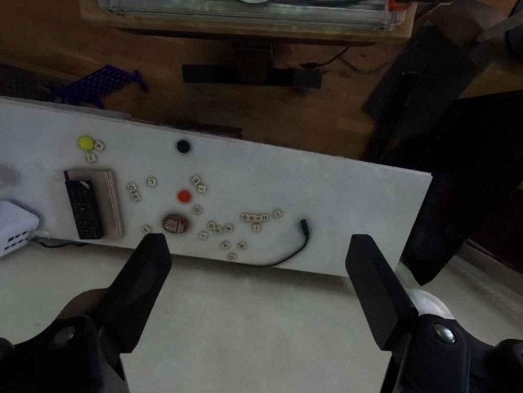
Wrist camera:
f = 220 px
**how far do my fingers have to go to hit the spot at (287,6), each way**
Right by 46 mm, up by 157 mm and forward by 383 mm

